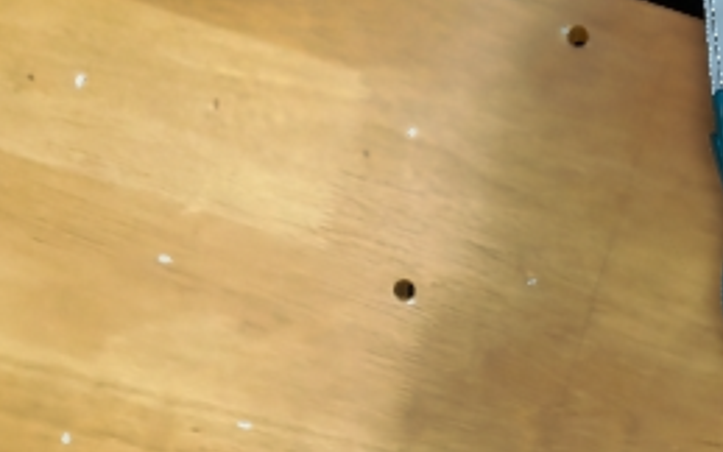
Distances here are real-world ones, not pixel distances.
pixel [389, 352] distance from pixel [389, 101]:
0.109 m
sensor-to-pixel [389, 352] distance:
0.434 m
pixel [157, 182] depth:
0.451 m
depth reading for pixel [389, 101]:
0.436 m
